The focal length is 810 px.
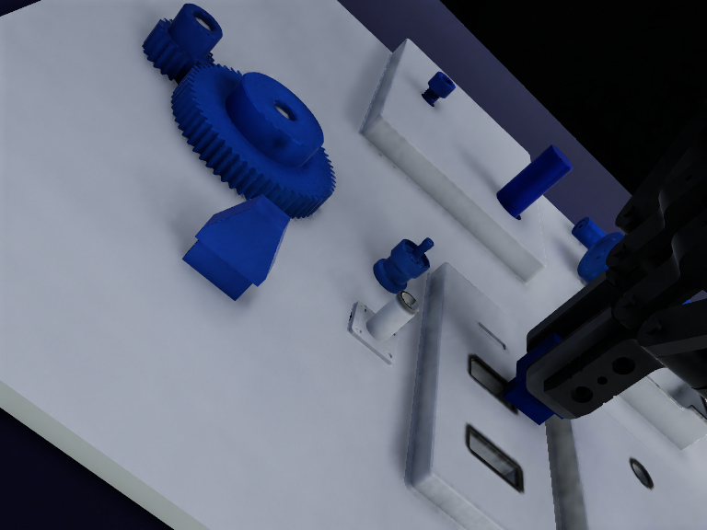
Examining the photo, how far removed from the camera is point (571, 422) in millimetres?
291

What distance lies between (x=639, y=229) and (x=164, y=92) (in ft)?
0.512

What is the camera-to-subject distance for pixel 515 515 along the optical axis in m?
0.222

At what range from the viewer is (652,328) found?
20.7cm

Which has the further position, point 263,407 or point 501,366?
point 501,366

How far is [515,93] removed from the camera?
28.73 inches

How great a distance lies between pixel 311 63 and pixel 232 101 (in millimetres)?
128

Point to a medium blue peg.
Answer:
(550, 172)

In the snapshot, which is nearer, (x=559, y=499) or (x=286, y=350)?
(x=286, y=350)

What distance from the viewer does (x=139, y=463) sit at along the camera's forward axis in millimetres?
156

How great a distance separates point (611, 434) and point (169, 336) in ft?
0.637

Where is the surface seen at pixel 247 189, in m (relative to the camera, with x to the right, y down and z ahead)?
(-0.033, -0.024, 0.250)

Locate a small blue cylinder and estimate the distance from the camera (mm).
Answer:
(443, 85), 412 mm

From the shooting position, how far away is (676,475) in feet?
1.082

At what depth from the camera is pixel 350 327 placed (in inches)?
9.56

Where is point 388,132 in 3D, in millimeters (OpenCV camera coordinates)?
(15, -59, 356)

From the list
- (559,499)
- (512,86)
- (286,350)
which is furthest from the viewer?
(512,86)

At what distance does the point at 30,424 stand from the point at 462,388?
0.137 metres

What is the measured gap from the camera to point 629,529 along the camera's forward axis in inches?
10.48
